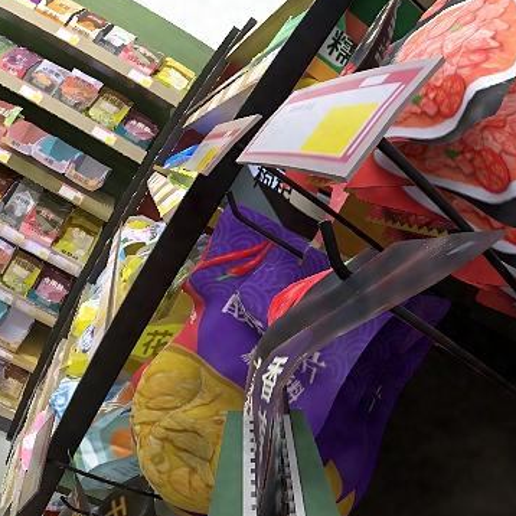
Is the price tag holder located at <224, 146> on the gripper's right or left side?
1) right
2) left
2) left
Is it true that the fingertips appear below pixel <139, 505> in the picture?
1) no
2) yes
1) no
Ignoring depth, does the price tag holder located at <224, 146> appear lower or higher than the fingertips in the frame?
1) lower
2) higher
2) higher
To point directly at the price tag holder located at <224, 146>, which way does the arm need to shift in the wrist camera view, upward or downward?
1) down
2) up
2) up
